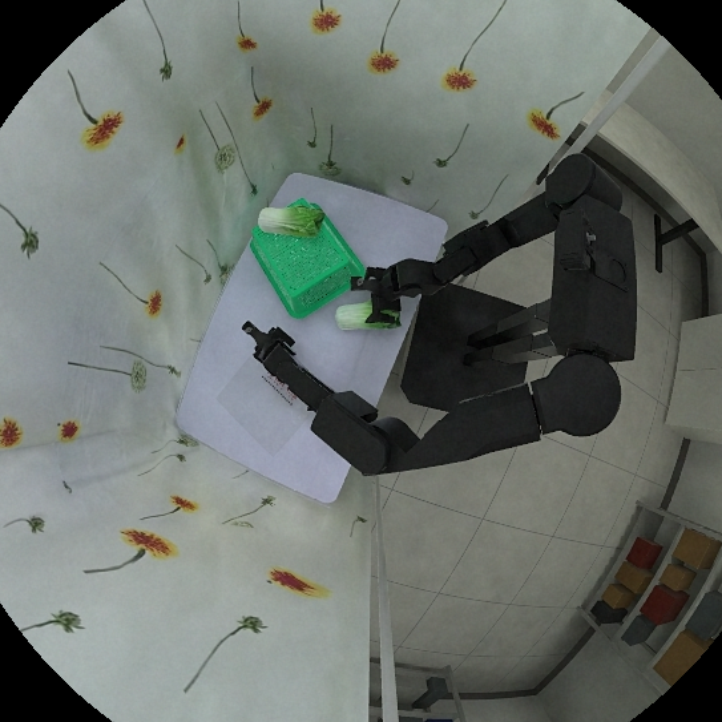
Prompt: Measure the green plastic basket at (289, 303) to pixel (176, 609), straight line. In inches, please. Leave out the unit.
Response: 32.1

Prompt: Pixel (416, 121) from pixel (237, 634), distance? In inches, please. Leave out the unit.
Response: 41.2

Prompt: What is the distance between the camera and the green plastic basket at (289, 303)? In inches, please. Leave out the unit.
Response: 35.2

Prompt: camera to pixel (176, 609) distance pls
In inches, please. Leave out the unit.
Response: 10.4

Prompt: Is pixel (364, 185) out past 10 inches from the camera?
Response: yes

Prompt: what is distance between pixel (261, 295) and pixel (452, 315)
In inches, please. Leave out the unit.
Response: 34.8

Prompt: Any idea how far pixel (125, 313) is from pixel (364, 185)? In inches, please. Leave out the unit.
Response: 32.7

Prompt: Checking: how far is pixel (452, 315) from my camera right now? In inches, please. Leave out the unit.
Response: 54.3

